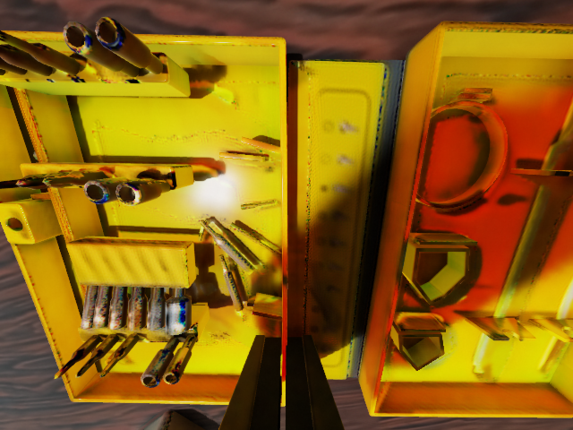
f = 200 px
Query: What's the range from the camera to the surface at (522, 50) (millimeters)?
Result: ~62 millimetres
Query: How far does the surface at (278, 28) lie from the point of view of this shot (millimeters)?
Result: ~69 millimetres
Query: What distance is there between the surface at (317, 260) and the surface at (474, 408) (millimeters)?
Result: ~105 millimetres
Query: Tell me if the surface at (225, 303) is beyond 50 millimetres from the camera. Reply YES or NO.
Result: YES
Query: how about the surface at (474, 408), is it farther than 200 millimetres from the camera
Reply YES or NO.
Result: NO
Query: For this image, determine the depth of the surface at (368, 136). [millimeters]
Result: ~74 millimetres
